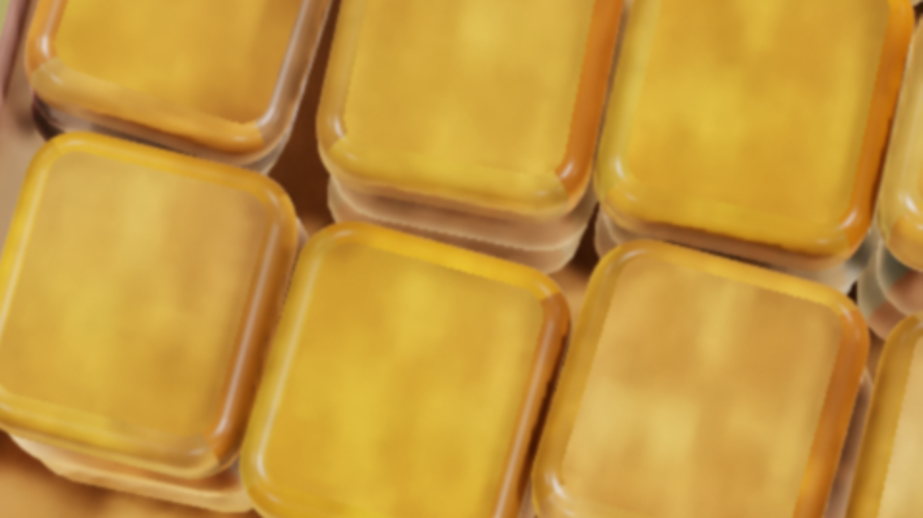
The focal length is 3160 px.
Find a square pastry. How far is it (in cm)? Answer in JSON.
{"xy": [735, 45], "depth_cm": 55.0}
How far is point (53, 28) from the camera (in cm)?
55.3
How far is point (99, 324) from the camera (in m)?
0.543
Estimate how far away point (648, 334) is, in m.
0.536
